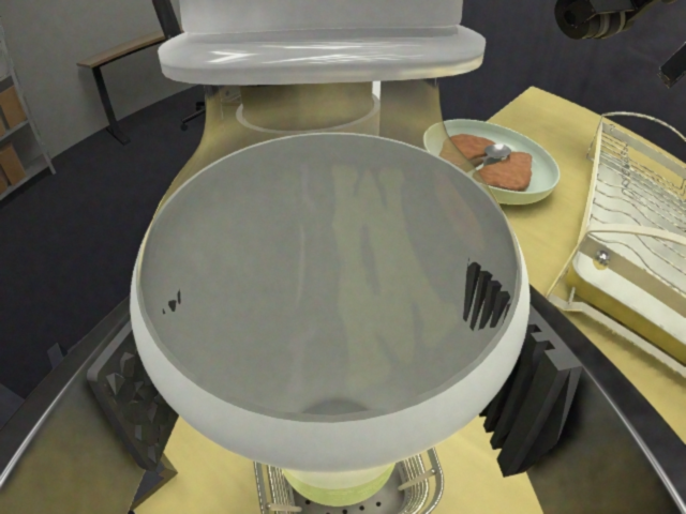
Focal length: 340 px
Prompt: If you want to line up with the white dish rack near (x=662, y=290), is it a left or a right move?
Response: right

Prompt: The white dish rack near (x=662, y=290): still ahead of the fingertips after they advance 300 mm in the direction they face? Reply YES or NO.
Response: NO

